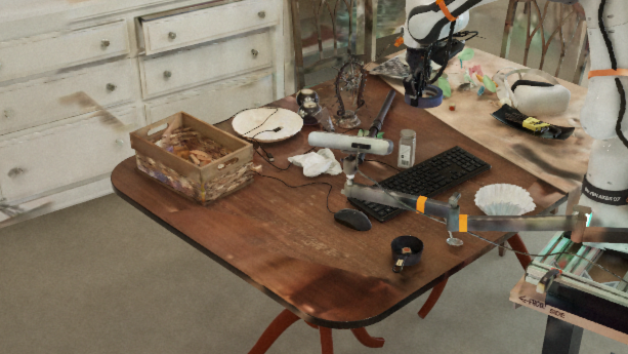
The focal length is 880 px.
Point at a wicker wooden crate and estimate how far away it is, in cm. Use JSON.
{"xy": [203, 191], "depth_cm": 236.2}
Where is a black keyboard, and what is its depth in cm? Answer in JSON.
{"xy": [453, 159], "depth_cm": 259.5}
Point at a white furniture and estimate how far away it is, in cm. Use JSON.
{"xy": [26, 157], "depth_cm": 358.9}
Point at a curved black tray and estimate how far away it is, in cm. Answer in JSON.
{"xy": [566, 134], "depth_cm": 274.5}
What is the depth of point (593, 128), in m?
1.960
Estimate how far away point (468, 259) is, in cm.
221.4
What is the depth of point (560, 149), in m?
2.706
